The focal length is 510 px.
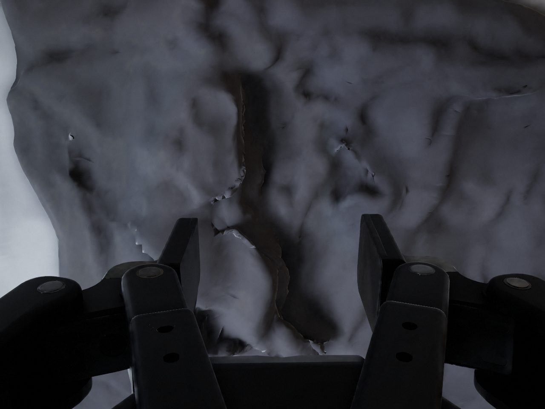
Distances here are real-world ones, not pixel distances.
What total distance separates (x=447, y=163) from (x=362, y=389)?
0.24 meters

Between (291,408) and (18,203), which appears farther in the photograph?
(18,203)

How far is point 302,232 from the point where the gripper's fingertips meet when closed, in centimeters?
12.3

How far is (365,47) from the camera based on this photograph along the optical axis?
264mm

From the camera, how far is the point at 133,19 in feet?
0.77

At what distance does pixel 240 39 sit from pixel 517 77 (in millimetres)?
156

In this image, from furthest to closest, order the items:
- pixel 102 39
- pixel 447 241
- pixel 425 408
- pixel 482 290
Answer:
pixel 447 241 → pixel 102 39 → pixel 482 290 → pixel 425 408

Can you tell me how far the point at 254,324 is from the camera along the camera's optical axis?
0.26m

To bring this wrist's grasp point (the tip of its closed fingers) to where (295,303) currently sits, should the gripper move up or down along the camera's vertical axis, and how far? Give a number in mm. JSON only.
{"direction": "down", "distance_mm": 45}

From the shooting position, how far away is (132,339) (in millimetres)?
86

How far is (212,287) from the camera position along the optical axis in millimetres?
258

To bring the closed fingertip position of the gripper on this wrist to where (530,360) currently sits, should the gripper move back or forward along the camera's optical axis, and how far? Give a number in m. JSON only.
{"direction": "back", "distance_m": 0.048}

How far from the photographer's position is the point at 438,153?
291 mm

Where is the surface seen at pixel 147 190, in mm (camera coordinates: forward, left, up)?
(247, 60, 7)

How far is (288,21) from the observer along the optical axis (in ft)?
0.82

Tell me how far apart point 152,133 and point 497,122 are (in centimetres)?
20.4

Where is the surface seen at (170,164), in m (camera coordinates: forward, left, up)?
(0.240, 0.048, 0.019)

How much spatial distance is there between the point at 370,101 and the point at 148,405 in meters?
0.24

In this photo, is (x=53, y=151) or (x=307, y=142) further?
(x=307, y=142)

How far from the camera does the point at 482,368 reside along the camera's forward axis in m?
0.11

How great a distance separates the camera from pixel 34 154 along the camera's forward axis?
0.25 m

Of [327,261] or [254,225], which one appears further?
[327,261]

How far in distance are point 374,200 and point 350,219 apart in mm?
16

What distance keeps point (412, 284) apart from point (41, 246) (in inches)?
8.89

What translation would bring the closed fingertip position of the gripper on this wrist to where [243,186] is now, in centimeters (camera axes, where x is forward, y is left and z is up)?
(9.7, 1.7, 2.1)

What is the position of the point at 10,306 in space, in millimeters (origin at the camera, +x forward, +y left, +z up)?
(102, 52, -20)

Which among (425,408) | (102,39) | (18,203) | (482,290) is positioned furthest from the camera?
(18,203)
